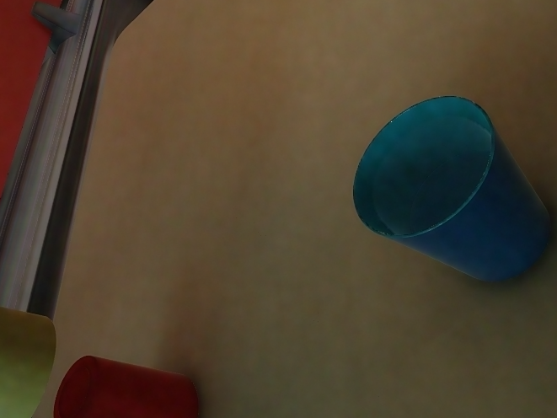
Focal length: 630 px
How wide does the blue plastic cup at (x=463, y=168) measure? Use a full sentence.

Width-wise, the blue plastic cup at (x=463, y=168) comes in at 6.8 cm.

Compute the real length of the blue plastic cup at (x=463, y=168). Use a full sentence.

In the real world, the longest dimension of the blue plastic cup at (x=463, y=168) is about 10.0 cm.

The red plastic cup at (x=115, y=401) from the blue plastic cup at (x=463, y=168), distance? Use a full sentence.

The distance from the red plastic cup at (x=115, y=401) to the blue plastic cup at (x=463, y=168) is 27.1 cm.

